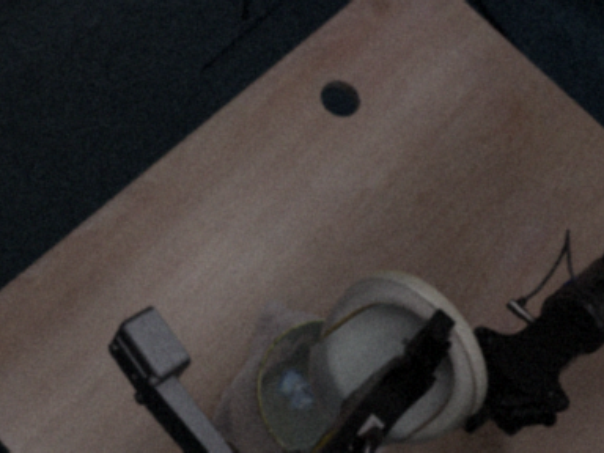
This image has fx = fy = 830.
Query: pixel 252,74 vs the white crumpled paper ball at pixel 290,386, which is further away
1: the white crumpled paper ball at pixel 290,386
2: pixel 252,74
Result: 2
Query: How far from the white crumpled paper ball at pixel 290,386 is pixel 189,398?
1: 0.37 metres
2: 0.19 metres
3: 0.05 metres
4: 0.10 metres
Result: 1
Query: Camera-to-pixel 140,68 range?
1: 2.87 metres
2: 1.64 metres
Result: 2
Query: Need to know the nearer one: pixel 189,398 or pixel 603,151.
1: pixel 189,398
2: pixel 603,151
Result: 1
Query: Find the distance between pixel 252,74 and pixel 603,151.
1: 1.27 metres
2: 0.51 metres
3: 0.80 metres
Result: 3
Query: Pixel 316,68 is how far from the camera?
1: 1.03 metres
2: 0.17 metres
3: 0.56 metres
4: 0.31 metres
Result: 1
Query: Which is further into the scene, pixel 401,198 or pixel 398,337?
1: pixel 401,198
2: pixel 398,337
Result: 1
